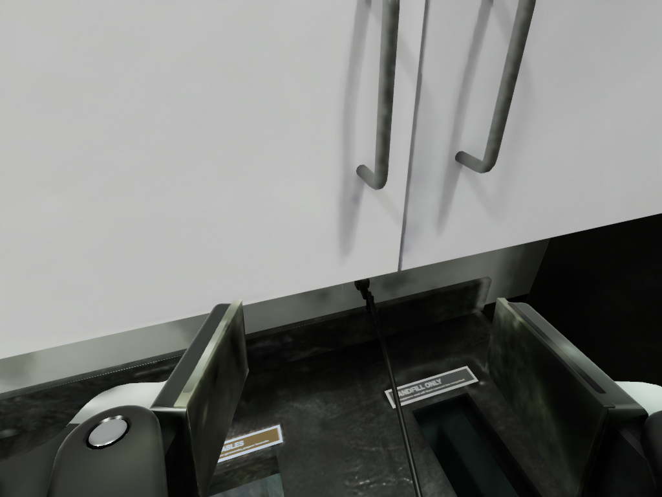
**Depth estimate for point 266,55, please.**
About 180 millimetres.

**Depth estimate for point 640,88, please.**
About 266 millimetres.

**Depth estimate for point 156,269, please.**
About 224 millimetres.

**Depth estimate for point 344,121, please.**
About 211 millimetres.

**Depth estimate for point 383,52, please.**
About 166 millimetres.

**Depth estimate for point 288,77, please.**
About 188 millimetres.

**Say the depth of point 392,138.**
Looks like 225 millimetres.

